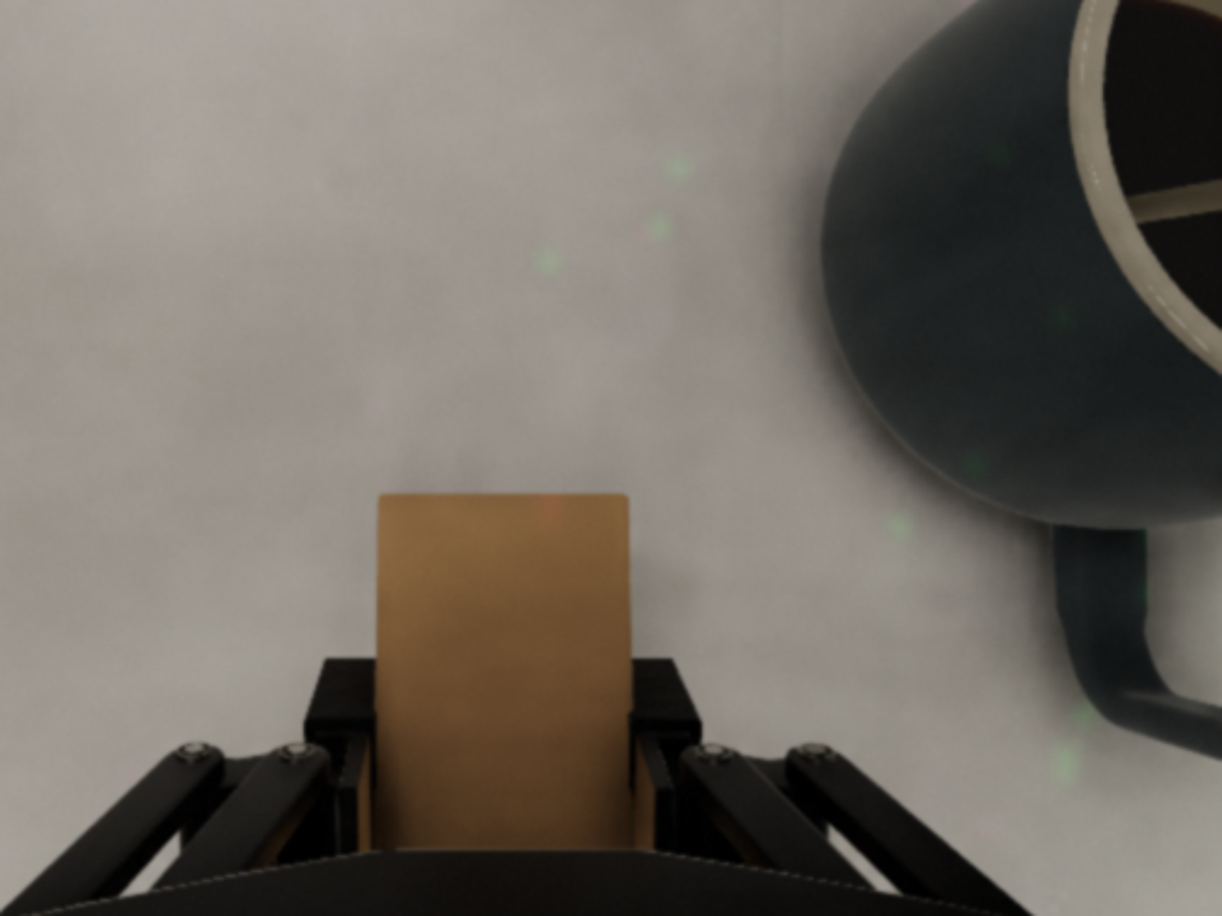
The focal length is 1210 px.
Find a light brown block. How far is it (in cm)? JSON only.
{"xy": [467, 611], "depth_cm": 13.6}
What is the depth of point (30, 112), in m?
0.225
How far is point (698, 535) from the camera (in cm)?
21.4
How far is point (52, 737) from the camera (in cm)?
21.0
